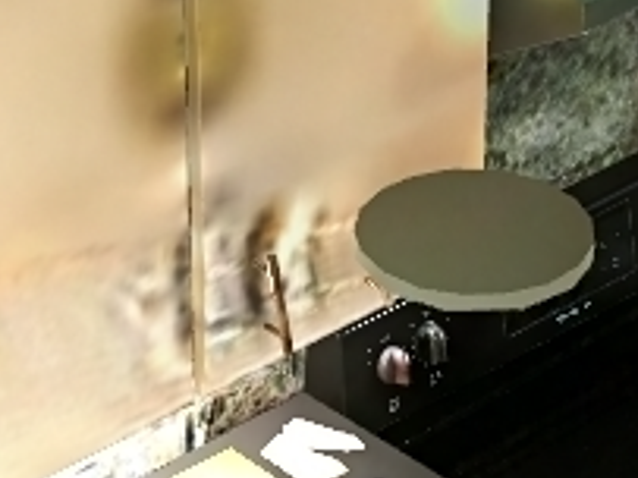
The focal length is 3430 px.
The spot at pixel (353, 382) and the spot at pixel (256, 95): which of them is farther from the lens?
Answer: spot at pixel (353, 382)
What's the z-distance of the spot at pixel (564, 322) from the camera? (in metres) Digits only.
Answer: 4.30
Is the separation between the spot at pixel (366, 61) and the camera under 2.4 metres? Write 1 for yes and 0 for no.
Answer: 0
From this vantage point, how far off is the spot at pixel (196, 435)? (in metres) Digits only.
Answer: 4.08
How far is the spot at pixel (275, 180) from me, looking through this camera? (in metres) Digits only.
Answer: 3.46
